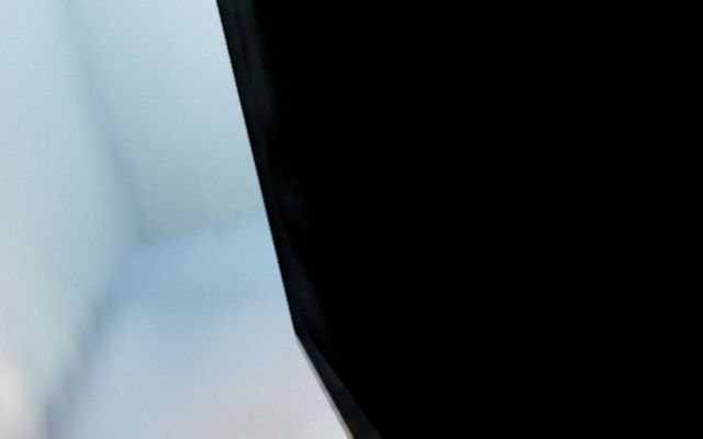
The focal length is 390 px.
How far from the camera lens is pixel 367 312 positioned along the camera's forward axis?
1410 mm

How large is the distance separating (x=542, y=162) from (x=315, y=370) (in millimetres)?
1912

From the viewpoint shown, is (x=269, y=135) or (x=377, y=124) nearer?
(x=377, y=124)

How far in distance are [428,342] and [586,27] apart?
0.803 m

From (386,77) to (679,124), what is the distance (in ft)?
1.950

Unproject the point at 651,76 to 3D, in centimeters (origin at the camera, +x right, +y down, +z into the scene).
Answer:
(32.0, -15.3, 41.9)

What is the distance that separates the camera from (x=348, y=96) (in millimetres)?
1090

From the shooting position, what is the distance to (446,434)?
1.089m

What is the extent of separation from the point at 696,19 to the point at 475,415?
856mm

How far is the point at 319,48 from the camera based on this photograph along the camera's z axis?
1.189 m

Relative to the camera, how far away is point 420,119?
816mm

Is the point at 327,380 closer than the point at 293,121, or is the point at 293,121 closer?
the point at 293,121

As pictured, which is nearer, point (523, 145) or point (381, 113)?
point (523, 145)

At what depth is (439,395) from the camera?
3.492ft

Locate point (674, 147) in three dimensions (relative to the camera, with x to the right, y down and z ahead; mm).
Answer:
(343, -76, 417)

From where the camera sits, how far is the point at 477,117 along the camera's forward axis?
0.667 metres

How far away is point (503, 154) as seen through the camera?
2.084ft

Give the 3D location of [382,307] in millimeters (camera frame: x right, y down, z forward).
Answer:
(101, 285, 1268)

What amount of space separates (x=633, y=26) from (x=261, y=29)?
155.1 centimetres

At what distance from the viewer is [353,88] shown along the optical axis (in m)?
1.054

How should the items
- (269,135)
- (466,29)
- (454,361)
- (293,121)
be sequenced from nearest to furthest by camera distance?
(466,29), (454,361), (293,121), (269,135)

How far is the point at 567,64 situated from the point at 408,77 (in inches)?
14.43

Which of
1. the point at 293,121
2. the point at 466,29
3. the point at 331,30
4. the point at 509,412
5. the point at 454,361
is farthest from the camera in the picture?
the point at 293,121
